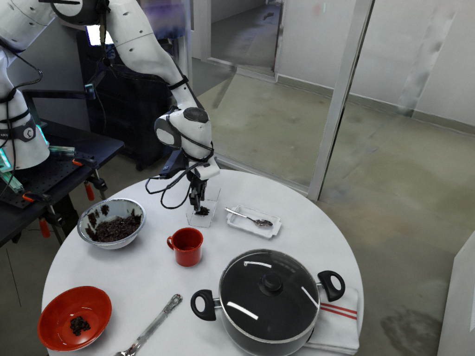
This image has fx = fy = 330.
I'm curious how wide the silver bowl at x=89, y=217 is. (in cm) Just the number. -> 20
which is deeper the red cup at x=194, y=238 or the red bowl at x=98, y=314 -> red cup
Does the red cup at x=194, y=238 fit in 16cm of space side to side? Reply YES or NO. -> YES
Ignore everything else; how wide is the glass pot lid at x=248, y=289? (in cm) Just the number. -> 24
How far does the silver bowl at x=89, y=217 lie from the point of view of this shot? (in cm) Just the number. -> 104
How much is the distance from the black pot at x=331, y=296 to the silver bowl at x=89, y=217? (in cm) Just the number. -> 75
